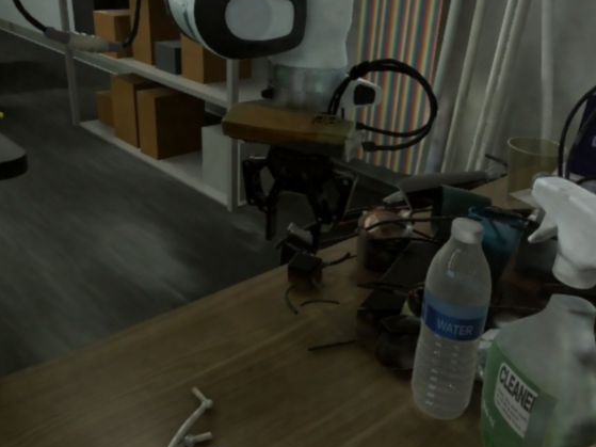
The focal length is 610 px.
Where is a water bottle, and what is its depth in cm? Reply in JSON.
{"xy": [449, 312], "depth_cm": 53.9}
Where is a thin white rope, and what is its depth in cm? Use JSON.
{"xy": [182, 430], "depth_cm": 54.8}
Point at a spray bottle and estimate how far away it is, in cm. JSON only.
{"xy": [551, 388], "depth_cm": 46.3}
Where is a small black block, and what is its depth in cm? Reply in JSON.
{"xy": [302, 275], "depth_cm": 78.9}
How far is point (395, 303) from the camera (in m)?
0.714
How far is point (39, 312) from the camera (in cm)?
176.0
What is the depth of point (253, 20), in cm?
58.6
